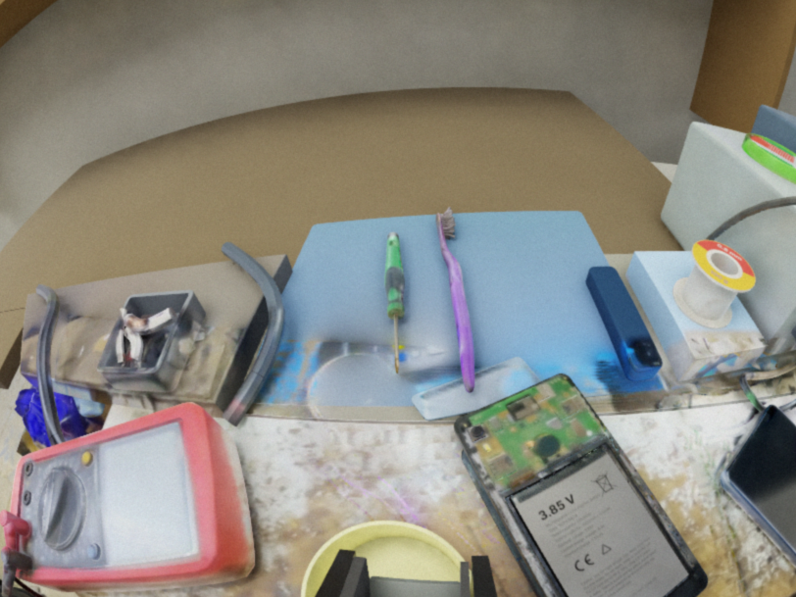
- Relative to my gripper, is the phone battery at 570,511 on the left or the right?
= right
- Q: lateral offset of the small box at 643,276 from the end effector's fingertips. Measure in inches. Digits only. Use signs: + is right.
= 5.9
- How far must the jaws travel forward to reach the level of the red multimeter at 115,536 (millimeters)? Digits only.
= 24
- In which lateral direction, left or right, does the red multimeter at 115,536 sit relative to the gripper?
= left
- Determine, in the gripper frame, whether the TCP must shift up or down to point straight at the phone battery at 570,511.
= down
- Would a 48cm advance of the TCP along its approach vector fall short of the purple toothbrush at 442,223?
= no
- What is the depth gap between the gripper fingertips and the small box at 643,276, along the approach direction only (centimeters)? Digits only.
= 18.8
